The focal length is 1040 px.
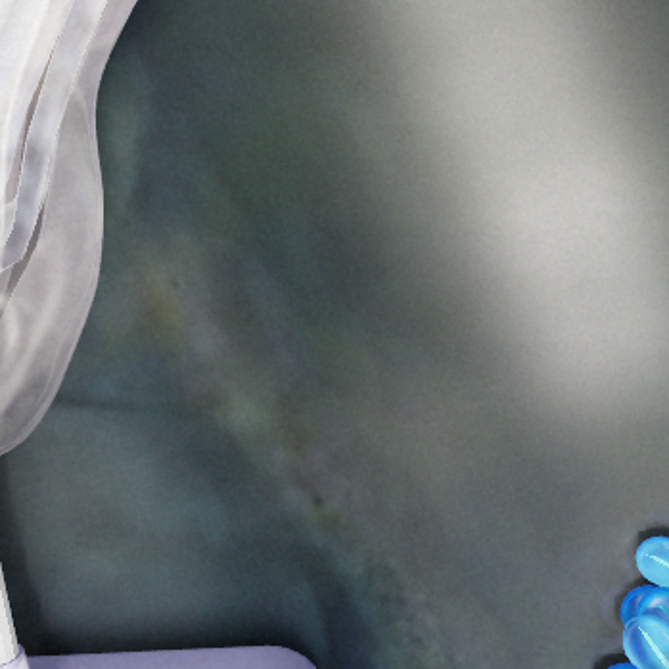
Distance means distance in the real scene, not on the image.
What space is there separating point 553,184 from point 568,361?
0.042 metres

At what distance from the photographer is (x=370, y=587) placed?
265mm

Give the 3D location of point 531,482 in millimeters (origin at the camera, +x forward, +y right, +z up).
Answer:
(250, 47, -35)

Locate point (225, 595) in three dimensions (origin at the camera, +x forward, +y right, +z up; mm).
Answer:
(270, -26, -63)

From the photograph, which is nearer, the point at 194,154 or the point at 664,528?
the point at 194,154

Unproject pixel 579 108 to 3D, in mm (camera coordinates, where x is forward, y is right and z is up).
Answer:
(214, 52, 48)

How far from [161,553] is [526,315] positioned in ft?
0.353

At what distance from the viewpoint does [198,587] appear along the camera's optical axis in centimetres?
27.0

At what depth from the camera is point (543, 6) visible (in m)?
0.206

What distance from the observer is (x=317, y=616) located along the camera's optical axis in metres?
0.270

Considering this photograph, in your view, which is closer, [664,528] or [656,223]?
[656,223]

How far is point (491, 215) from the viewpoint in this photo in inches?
8.86

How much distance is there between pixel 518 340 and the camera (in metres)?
0.236

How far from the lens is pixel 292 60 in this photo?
0.217 m

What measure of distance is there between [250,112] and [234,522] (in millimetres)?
101

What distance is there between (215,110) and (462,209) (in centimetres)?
5.8

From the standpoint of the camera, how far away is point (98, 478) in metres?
0.261

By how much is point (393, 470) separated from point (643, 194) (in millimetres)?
88

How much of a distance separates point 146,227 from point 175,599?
0.096m

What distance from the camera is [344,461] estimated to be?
252mm
